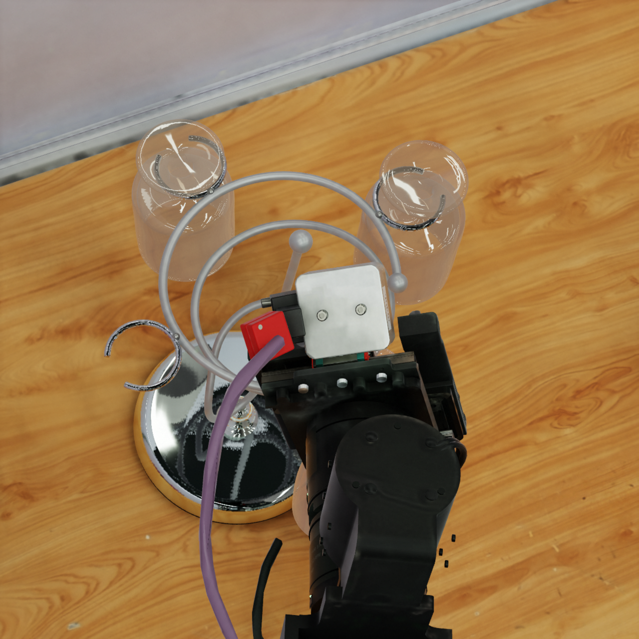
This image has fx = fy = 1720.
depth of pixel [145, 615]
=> That's 1.22 meters.
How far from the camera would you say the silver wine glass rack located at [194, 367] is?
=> Roughly 1.28 meters from the viewpoint.
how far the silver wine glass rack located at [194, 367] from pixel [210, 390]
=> I get 0.08 meters.
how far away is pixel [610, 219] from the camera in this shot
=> 1.40 meters from the camera.
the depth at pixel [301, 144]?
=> 1.39 meters.
